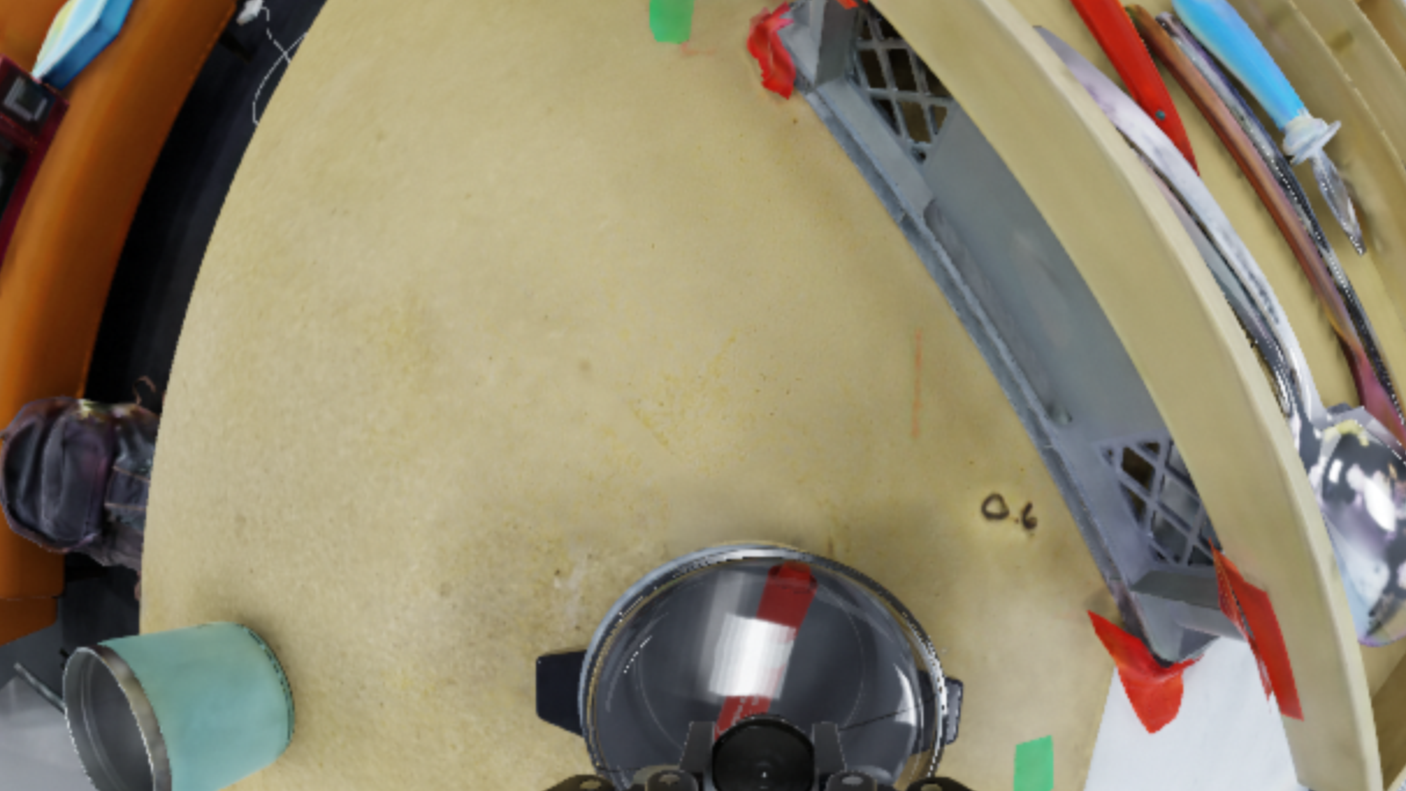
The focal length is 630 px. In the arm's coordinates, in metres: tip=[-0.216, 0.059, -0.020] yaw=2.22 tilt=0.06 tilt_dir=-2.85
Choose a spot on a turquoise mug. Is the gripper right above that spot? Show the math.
Turquoise mug: at (216, 708)
Spot straight below the gripper: (762, 702)
Error right in the picture ≈ -0.263 m
Error up in the picture ≈ -0.031 m
Picture right, in the arm's axes = (cos(yaw), sin(yaw)) = (cos(2.22), sin(2.22)) = (-0.605, 0.797)
Picture up, in the arm's axes = (-sin(yaw), cos(yaw)) = (-0.797, -0.605)
Move = error right × picture right + error up × picture up = -0.263 × (-0.605, 0.797) + (-0.031) × (-0.797, -0.605) = (0.184, -0.191) m
New position = tip + move = (-0.216, 0.059) + (0.184, -0.191) = (-0.032, -0.132) m
Distance to move = √(0.184² + (-0.191)²) = 0.265 m
Lined up (within 0.02 m)? 0.265 ≥ 0.02, so no
